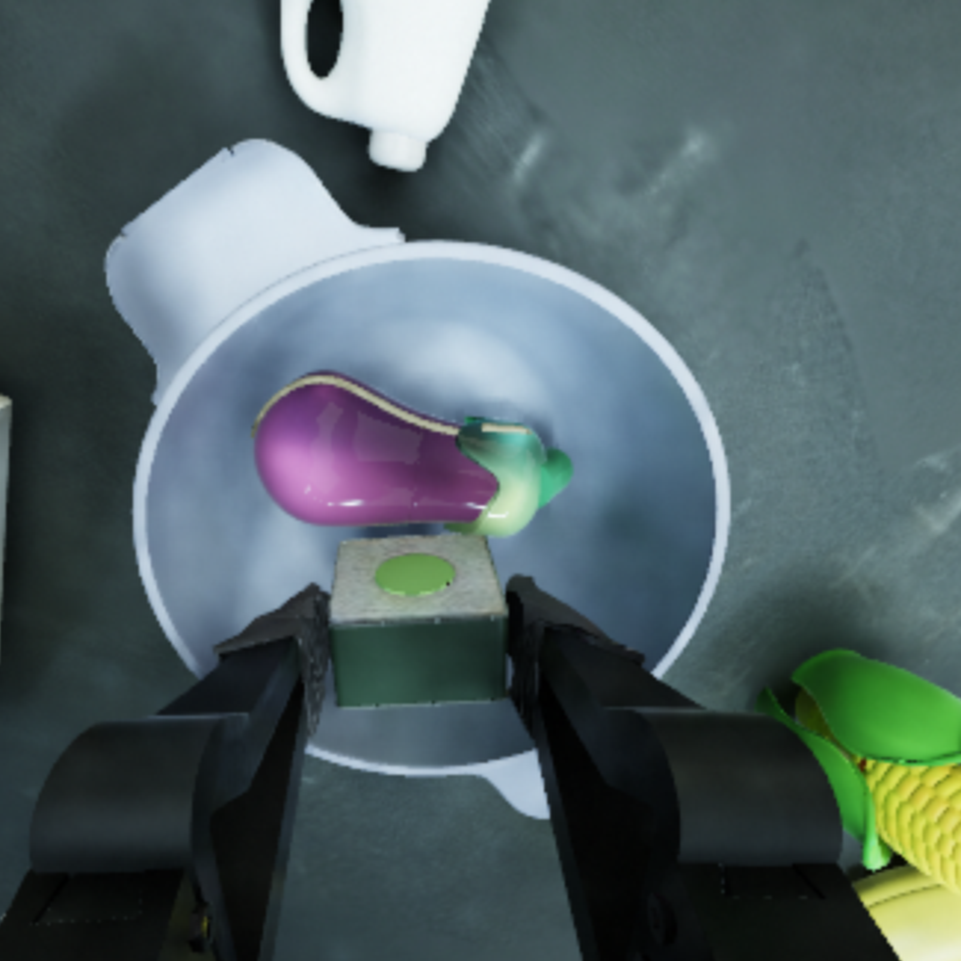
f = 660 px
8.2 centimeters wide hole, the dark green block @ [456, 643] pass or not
yes

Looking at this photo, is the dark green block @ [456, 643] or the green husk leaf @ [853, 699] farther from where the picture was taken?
My answer is the green husk leaf.

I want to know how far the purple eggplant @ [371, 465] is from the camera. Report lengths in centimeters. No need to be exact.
Close to 15 centimeters.

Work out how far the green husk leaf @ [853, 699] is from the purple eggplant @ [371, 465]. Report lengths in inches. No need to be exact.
approx 6 inches

